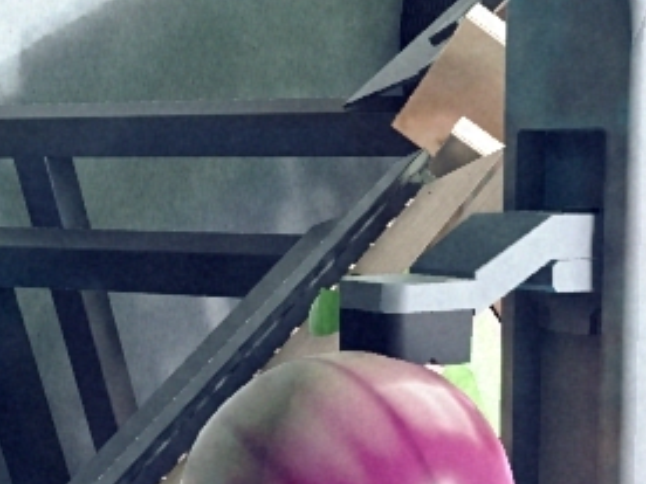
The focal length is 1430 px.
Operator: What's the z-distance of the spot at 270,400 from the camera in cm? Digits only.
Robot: 22.4
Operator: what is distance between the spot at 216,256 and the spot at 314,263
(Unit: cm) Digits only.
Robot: 17.2
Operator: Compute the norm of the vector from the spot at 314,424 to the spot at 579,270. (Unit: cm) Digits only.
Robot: 6.6
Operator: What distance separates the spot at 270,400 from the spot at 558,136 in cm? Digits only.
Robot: 8.9
